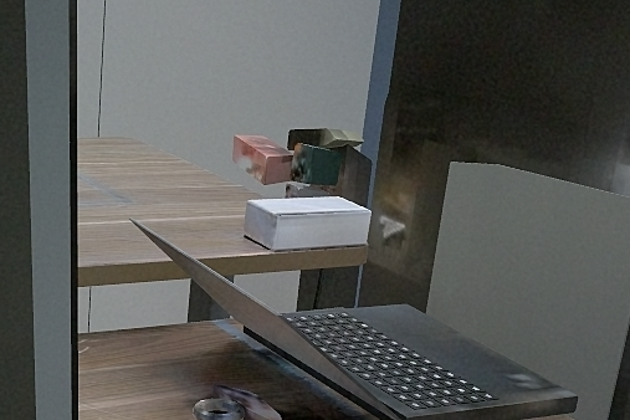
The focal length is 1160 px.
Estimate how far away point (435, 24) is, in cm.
301.0
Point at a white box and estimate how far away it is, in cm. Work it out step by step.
Location: (273, 219)
Edge pixels: (243, 225), (370, 220)
Size in pixels = √((370 − 243)² + (225 − 220)²) = 127 px
True size ≈ 15.6 cm
Distance from the camera = focal length × true size ÷ size in pixels = 1160 × 15.6 ÷ 127 = 142.5 cm
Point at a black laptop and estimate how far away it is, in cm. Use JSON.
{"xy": [372, 344], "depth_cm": 125.4}
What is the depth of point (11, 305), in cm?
53.3
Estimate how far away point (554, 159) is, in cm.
270.1
